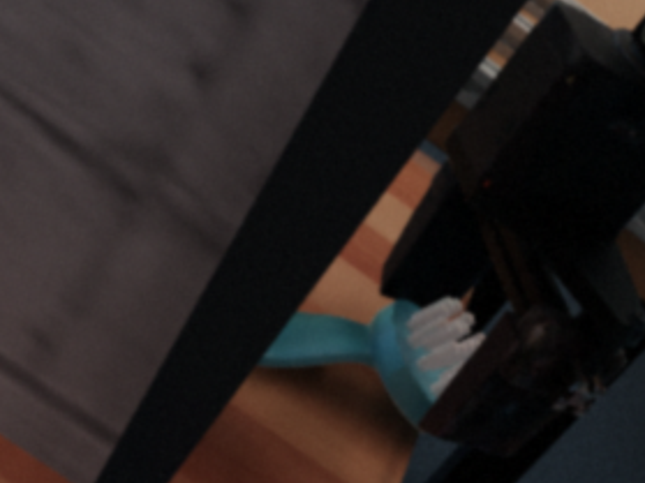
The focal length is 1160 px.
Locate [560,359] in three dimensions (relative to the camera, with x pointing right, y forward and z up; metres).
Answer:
(0.057, 0.277, -0.028)

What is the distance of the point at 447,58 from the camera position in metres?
0.157

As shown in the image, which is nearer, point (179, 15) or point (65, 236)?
point (179, 15)

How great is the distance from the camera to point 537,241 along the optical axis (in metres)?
0.277

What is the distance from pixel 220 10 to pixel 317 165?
0.144 feet

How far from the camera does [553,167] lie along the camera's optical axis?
0.273 metres

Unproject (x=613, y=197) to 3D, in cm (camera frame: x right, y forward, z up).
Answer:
(7.2, 28.2, 1.1)

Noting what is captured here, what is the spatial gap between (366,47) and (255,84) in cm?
4.6

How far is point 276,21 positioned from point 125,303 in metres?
0.065

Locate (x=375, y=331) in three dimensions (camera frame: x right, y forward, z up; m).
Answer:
(0.015, 0.321, -0.025)

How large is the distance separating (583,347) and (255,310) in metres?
0.121

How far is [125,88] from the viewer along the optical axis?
0.210m

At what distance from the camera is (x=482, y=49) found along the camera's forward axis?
156 mm

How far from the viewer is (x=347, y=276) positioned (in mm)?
375

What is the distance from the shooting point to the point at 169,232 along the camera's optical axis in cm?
21.9

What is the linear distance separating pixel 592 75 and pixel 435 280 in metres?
0.107

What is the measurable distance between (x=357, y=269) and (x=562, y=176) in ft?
0.388

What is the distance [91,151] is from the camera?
0.217 meters

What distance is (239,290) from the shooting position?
0.181 metres
